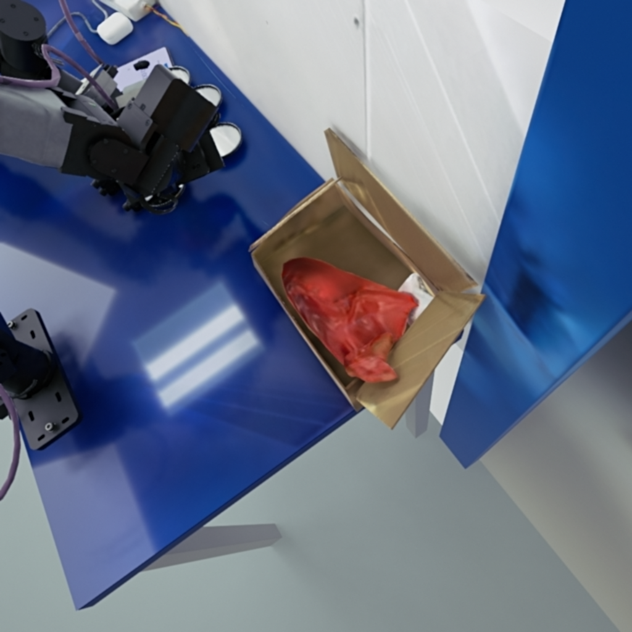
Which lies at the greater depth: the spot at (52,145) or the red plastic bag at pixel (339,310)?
the red plastic bag at pixel (339,310)
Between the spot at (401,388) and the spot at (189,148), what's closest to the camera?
the spot at (401,388)
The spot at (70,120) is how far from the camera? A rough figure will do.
around 40 cm
